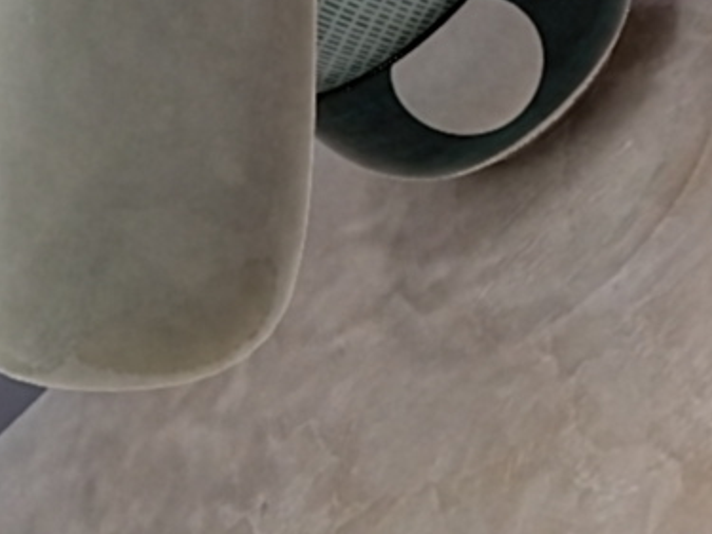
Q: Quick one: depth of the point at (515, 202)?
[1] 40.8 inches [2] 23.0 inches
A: 2
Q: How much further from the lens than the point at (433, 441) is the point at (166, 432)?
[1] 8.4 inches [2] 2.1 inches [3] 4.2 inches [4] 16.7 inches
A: 3
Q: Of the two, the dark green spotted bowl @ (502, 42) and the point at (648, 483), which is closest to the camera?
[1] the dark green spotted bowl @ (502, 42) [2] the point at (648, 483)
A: 2
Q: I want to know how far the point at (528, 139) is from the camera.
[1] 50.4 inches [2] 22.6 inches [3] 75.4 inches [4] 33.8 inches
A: 2
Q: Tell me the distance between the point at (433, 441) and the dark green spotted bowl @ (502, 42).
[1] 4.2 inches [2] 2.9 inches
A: 1
